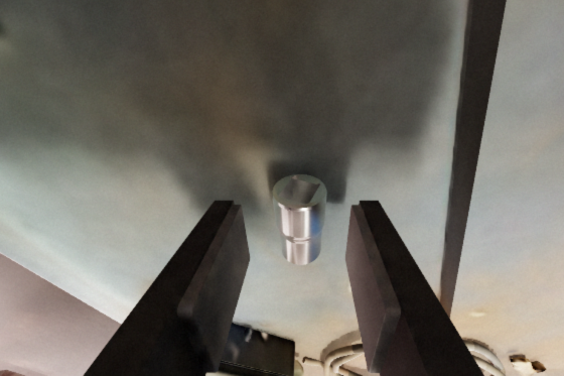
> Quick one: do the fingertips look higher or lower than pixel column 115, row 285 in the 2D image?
higher
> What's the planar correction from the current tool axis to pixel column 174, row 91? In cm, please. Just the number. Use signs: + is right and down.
(-4.3, -4.8)
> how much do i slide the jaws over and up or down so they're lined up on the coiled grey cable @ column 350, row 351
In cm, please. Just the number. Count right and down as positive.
(+4.1, +15.8)
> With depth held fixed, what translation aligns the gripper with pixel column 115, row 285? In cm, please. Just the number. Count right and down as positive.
(-12.8, +7.9)
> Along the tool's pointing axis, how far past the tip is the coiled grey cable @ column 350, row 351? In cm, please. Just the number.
3.1
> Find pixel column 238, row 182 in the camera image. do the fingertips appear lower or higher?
lower
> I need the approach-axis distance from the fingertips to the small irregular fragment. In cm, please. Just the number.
2.5
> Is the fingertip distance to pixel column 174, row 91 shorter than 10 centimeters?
yes
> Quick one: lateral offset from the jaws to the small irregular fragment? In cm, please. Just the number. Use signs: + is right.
+18.3
